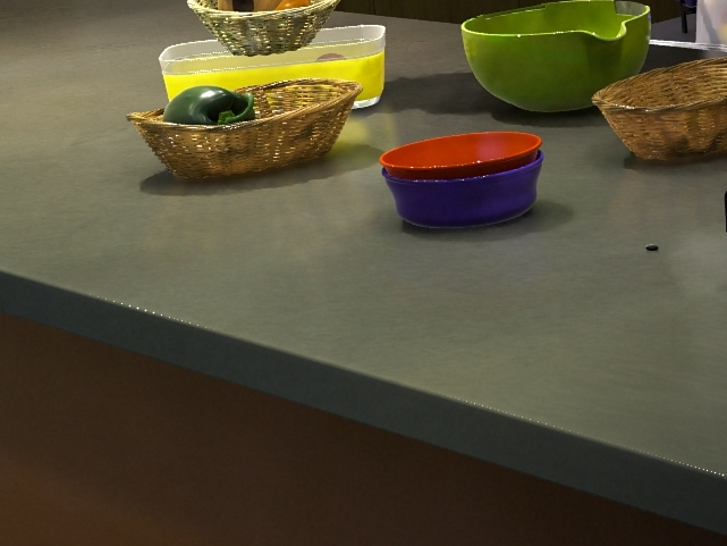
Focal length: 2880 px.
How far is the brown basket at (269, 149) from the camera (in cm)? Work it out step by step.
Physical size ≈ 19.7 cm
Edges: (152, 148), (351, 108)
Size in the image = √((351 - 152)² + (148 - 108)²) = 203 px
Depth = focal length × physical size / size in the image = 2880 × 19.7 / 203 = 279.5 cm
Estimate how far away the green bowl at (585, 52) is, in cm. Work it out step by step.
Physical size ≈ 17.5 cm
Edges: (469, 66), (648, 46)
Size in the image = √((648 - 469)² + (66 - 46)²) = 180 px
Depth = focal length × physical size / size in the image = 2880 × 17.5 / 180 = 280.0 cm
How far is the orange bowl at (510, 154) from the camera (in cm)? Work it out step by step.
Physical size ≈ 13.2 cm
Edges: (382, 165), (538, 148)
Size in the image = √((538 - 382)² + (165 - 148)²) = 157 px
Depth = focal length × physical size / size in the image = 2880 × 13.2 / 157 = 242.1 cm
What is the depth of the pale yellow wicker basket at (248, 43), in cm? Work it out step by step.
Physical size ≈ 13.7 cm
Edges: (204, 24), (335, 7)
Size in the image = √((335 - 204)² + (24 - 7)²) = 132 px
Depth = focal length × physical size / size in the image = 2880 × 13.7 / 132 = 298.9 cm
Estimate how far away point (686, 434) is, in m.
1.810
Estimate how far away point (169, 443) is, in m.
2.933
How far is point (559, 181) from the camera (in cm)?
255.3
